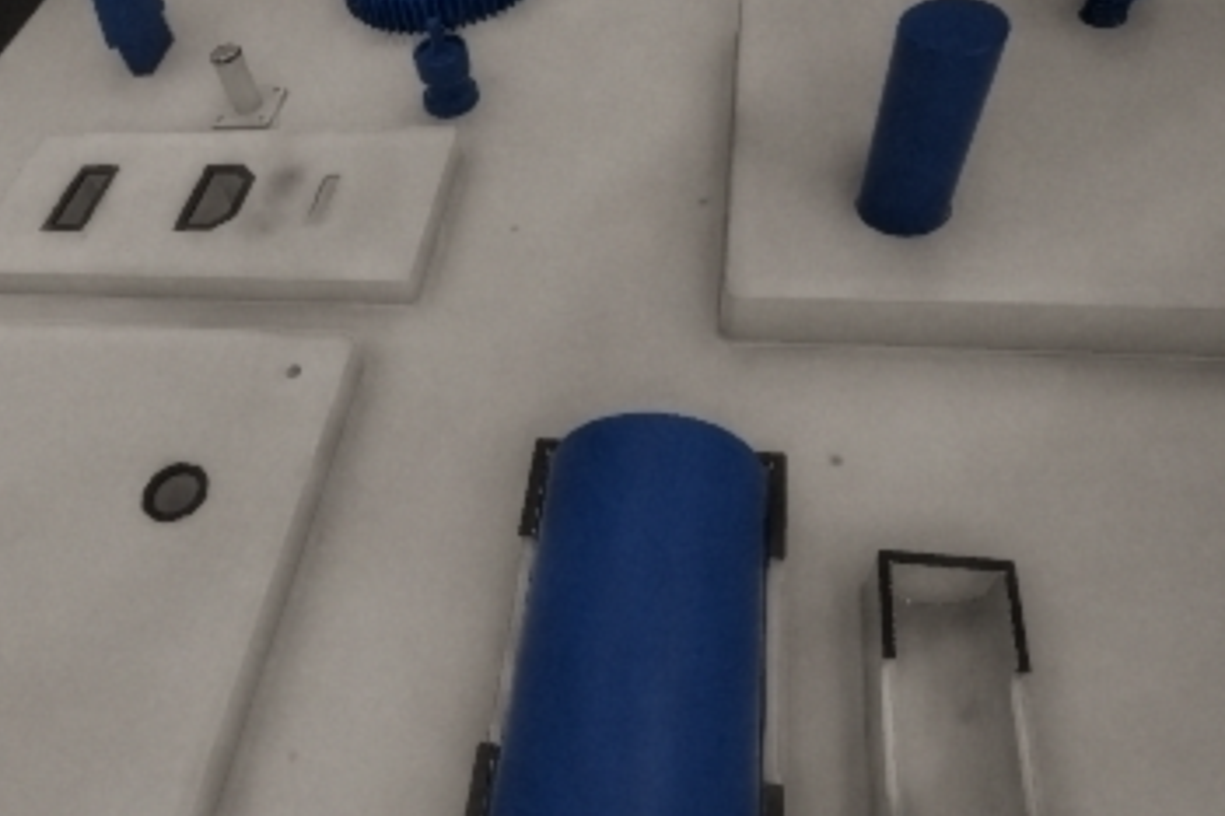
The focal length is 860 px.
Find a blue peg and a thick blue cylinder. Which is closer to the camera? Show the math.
Blue peg: pixel (915, 120), depth ≈ 14.0 cm
Thick blue cylinder: pixel (677, 807), depth ≈ 9.4 cm
Comparison: 9.4 < 14.0
Closer: thick blue cylinder
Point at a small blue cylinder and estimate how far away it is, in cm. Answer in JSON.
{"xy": [449, 61], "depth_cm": 20.9}
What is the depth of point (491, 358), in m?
0.175
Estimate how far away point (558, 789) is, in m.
0.097
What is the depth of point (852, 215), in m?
0.163
